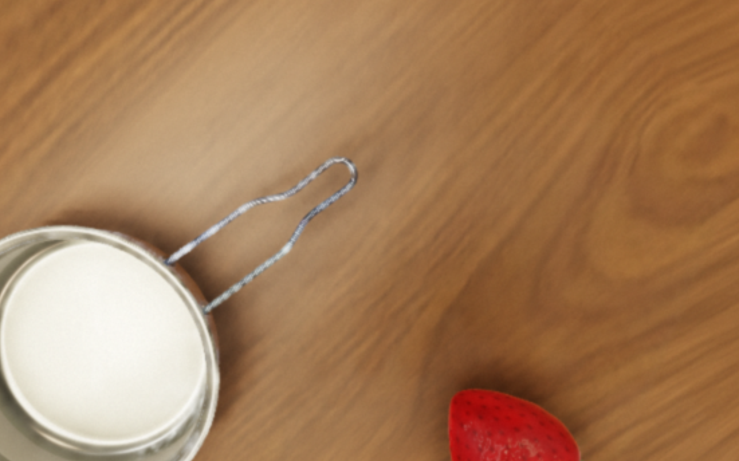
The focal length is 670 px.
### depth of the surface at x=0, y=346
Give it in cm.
23.8 centimeters or so.

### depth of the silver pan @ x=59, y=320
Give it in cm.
23.6 centimeters or so.

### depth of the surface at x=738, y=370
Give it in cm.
24.3 centimeters or so.

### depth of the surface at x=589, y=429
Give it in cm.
24.6 centimeters or so.

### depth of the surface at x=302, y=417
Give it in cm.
24.4 centimeters or so.

